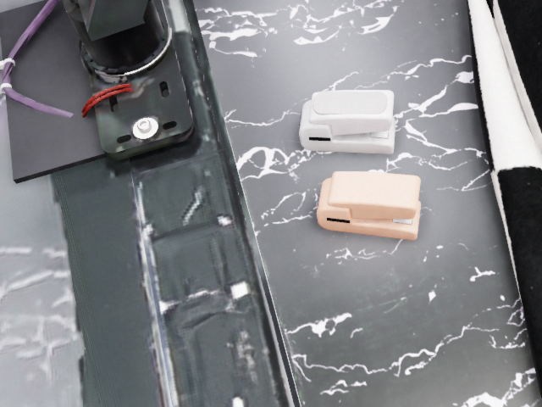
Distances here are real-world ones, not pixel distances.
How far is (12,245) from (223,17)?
0.25 metres

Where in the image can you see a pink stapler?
(354,195)

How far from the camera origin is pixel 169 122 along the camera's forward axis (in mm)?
542

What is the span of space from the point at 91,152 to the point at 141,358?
168 mm

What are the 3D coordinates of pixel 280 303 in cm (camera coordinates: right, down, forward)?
(0.6, 6.5, 47.5)

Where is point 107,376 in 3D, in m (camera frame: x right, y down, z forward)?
(-0.104, 0.110, 0.466)

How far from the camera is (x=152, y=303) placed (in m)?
0.49

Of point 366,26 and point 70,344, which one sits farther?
point 366,26

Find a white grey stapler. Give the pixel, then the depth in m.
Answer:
(350,124), 0.494 m

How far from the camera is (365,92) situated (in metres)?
0.49

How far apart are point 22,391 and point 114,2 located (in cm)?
25.9

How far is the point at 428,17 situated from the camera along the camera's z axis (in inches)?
22.81

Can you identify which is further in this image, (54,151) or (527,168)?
(54,151)

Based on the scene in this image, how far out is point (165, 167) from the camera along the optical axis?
54.4 cm

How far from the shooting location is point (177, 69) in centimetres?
56.6

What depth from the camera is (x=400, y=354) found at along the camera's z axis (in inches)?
17.65

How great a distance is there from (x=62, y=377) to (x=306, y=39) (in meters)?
0.31

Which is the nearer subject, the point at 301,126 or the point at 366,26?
the point at 301,126

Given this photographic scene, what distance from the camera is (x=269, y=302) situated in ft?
1.59
